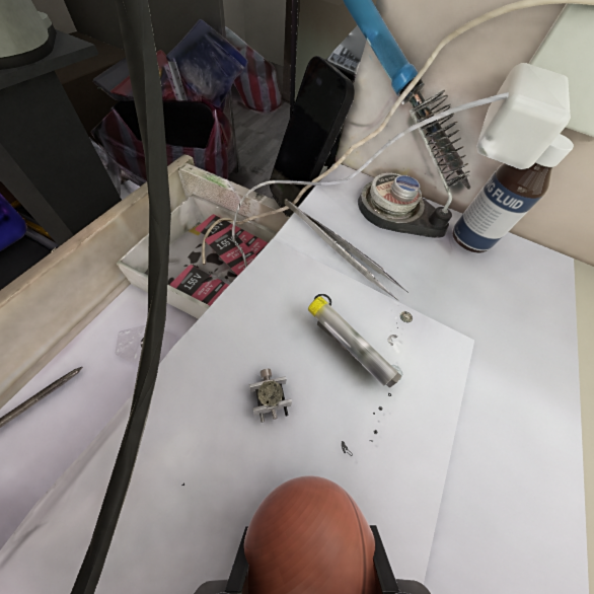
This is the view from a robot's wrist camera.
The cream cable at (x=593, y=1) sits 18 cm from the camera.
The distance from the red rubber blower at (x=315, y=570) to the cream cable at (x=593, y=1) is 35 cm.
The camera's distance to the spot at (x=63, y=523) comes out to 16 cm.
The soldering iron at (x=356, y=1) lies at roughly 25 cm from the camera.
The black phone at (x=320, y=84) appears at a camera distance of 32 cm.
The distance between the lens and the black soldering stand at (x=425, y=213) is 32 cm.
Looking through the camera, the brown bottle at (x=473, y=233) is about 29 cm away.
